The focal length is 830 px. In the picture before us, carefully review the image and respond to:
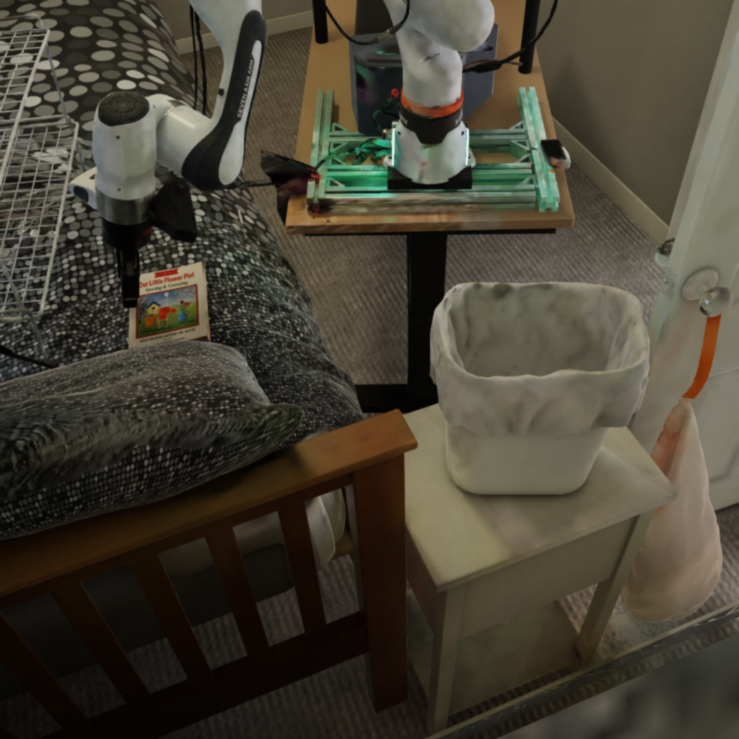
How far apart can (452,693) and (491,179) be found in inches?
40.97

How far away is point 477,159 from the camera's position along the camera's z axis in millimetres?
1799

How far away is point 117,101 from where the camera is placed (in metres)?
1.146

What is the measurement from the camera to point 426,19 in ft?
4.526

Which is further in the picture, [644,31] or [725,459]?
[644,31]

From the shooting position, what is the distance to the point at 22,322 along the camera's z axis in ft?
4.700

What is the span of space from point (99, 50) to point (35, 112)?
1.070ft

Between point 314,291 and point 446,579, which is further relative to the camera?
point 314,291

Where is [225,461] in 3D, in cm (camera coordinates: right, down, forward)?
(-16.9, 10.8, 97.4)

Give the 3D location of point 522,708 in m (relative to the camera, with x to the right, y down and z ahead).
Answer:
(0.310, 0.686, 1.676)

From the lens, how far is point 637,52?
8.145 feet

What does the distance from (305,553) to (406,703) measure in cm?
70.3

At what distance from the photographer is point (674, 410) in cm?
145.5

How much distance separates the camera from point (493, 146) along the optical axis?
1812 millimetres

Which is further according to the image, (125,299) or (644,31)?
(644,31)

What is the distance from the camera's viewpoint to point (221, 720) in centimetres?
170.6

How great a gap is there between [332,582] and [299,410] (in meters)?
1.019
